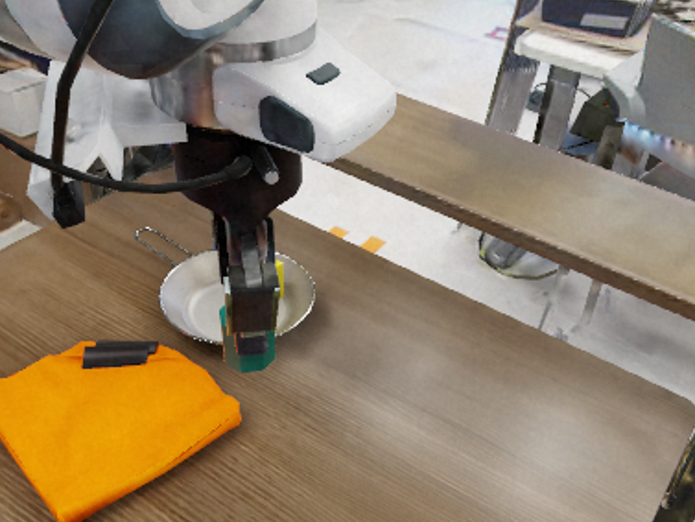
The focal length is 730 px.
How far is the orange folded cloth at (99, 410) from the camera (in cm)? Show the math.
True size ≈ 14.3 cm
Edges: (15, 460), (187, 359)
Size in pixels = √((187 - 15)² + (460 - 359)²) = 199 px
Distance = focal length · true size / size in pixels = 730 · 14.3 / 199 = 52.5 cm
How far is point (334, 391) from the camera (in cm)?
60.2
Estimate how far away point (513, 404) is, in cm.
61.0
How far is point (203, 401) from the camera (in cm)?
56.5
